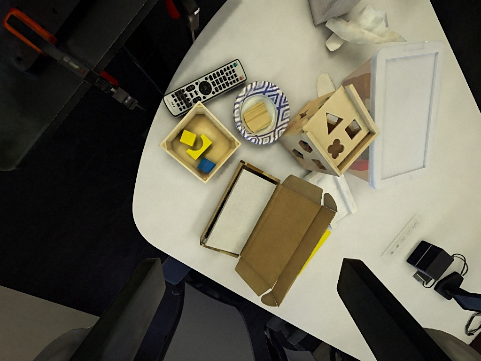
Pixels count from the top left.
Prompt: The wooden shape sorter cube located at (345, 147), left or right of the fingertips, and how much? No need to be exact.
Response: right by 24 cm

Prompt: How far in the gripper's pointing direction does the blue patterned paper bowl located at (268, 90) lie beyond the fingertips? No need to be exact.
Response: 38 cm

Prompt: how much to nudge the hand left or right for the white rectangular slab located at (234, 209)
No need to be exact.
Response: left by 2 cm

